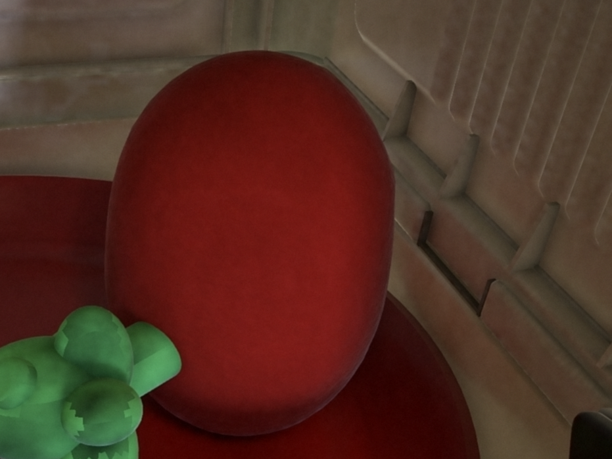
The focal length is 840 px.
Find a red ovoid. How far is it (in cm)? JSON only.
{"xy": [273, 223], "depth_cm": 17.9}
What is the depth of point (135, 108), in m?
0.32
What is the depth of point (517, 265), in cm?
21.6
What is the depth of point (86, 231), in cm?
30.4
